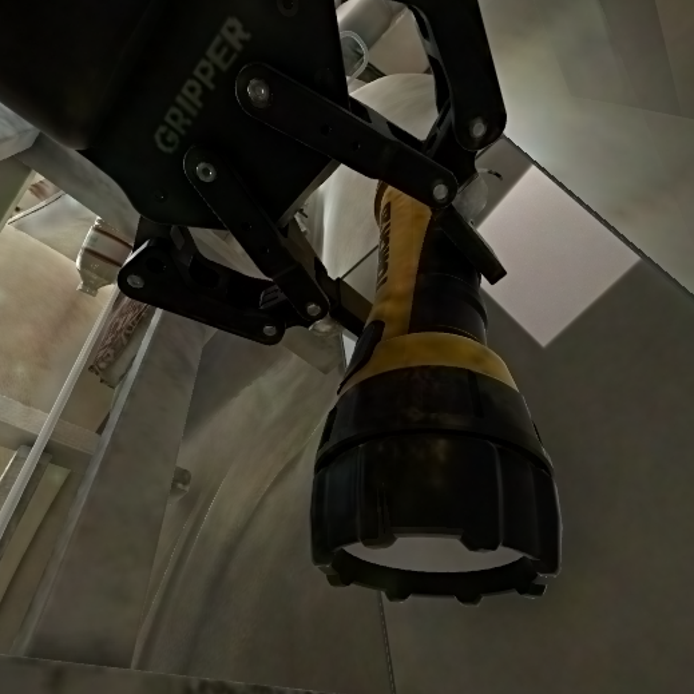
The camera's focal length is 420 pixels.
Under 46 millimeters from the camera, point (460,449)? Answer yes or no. No.
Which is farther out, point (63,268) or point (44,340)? Point (63,268).
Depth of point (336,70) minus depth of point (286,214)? Roughly -23 millimeters.
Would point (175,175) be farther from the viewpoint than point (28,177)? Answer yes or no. No.
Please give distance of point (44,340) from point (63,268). Roughly 233 millimeters.
